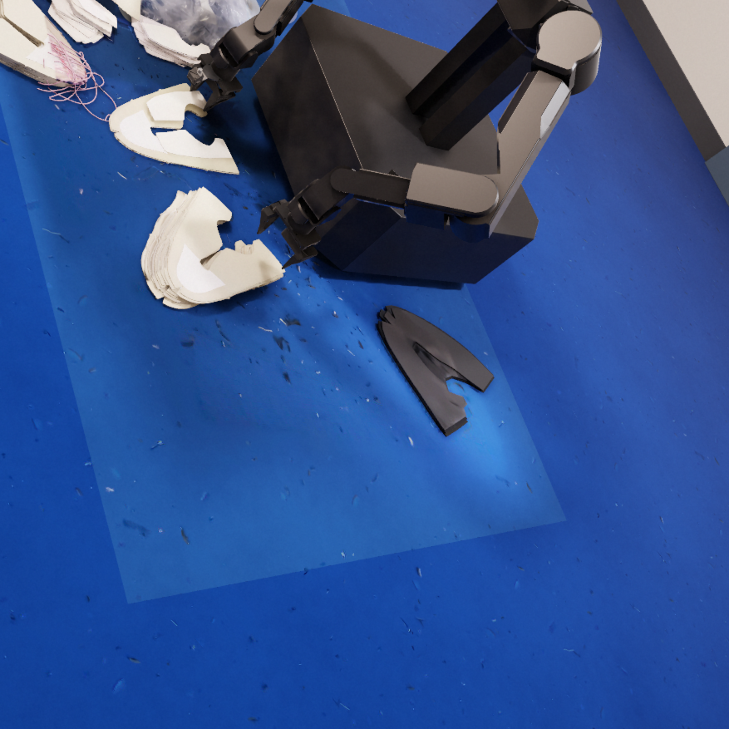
closer one? pixel 342,399 / pixel 616,469
Going with pixel 342,399.
Can you tell me whether pixel 455,631 or pixel 378,268 is closer to the camera?
Pixel 455,631 is closest.
From this vantage point, how far off is pixel 552,47?
That's 178 cm.
What's the front-to-back distance from pixel 524,2 to pixel 667,688, relative to the camera?
Around 34 cm, I think.
How far do you reckon pixel 524,2 is from pixel 616,469?
It's about 126 cm.
